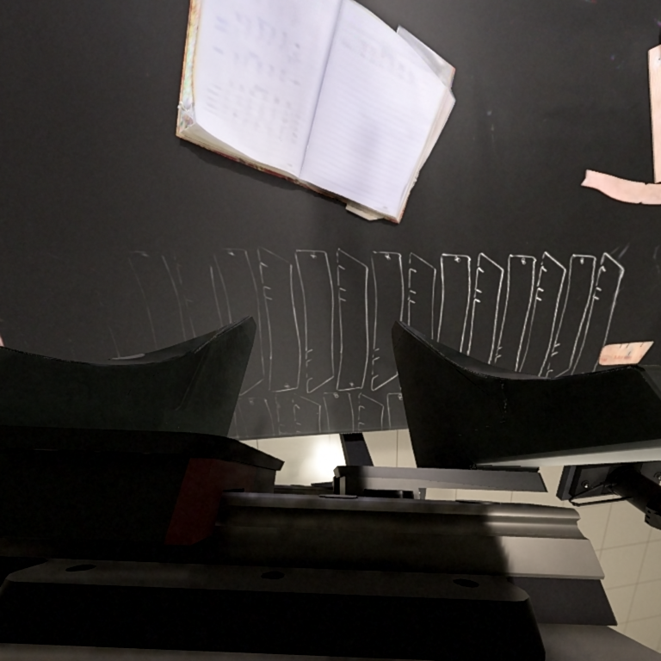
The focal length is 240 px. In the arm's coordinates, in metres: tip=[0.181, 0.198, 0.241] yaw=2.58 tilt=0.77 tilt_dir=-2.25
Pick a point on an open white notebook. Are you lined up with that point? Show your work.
Open white notebook: at (349, 93)
Spot straight below the gripper: (312, 288)
Offset right in the picture ≈ 0.043 m
Offset up in the picture ≈ 0.248 m
Picture right, in the arm's axes = (cos(yaw), sin(yaw)) = (cos(2.58), sin(2.58)) = (-0.846, 0.533)
Picture up, in the arm's axes = (-sin(yaw), cos(yaw)) = (-0.533, -0.846)
Move = offset right · picture right + offset up · picture up = 0.043 · (-0.846, 0.533) + 0.248 · (-0.533, -0.846) = (-0.169, -0.187) m
Goal = tip + move = (0.181, 0.198) + (-0.169, -0.187) = (0.012, 0.011) m
Length of the move = √((-0.169)² + (-0.187)²) = 0.252 m
Lined up (within 0.02 m)? 0.252 ≥ 0.02, so no
